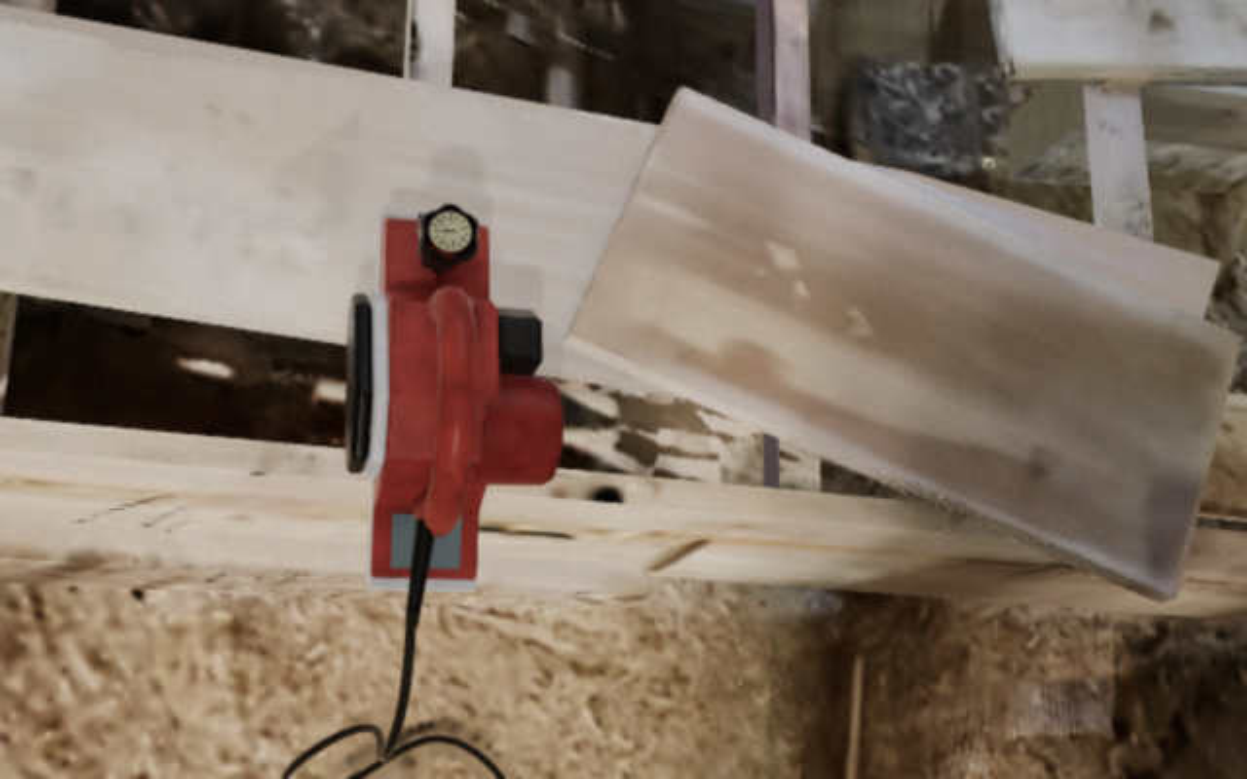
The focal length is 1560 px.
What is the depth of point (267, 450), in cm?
107.3
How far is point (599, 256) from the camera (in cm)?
117.9
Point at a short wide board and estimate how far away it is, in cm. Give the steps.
Location: (755, 236)
Edges: (619, 214), (1209, 469)
Size in pixels = sqrt((1209 - 619)**2 + (469 - 214)**2) = 643 px
Physical size ~ 51.0 cm
Distance from the camera = focal length * physical size / size in pixels = 1560 * 51.0 / 643 = 123.7 cm
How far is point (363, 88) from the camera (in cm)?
116.2
